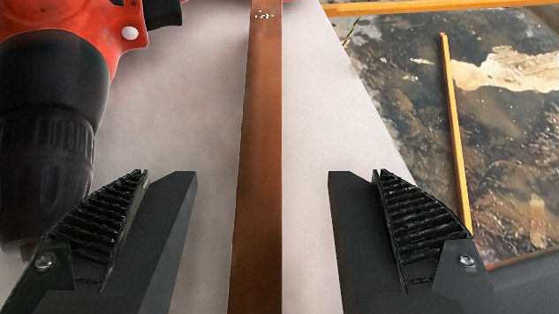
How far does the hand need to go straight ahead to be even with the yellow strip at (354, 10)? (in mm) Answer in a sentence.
To be level with the yellow strip at (354, 10), the gripper must still advance 212 millimetres.
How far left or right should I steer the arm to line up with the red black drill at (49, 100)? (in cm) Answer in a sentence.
I need to move sideways to line up with the red black drill at (49, 100), and the move is 9 centimetres left.
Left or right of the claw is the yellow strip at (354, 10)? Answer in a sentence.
Measured against the claw, the yellow strip at (354, 10) lies right.
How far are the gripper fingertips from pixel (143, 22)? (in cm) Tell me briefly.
Straight-line range from the fingertips to pixel (143, 22): 12 centimetres.
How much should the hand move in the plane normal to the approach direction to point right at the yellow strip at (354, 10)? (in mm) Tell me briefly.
The gripper should go 73 millimetres right and 16 millimetres up.
